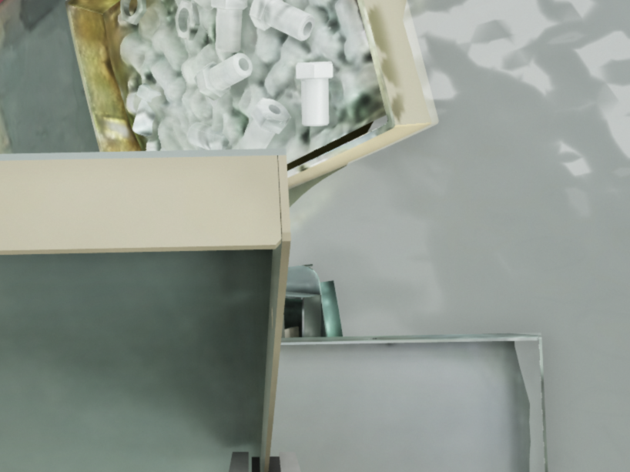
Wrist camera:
Tell me which of pixel (21,108) and the white plastic fastener located at (313,93) is more distant from the lens.
Answer:
pixel (21,108)
Tell me how far into the scene pixel (322,445) sits, measured from the camera. Use m.
Answer:
about 0.348 m
What's the range from the camera to pixel (17,134) (m)?
Answer:
about 0.524 m
Find the distance between pixel (99,182) and the white plastic fastener located at (313,93). Use m.
Answer:
about 0.238 m
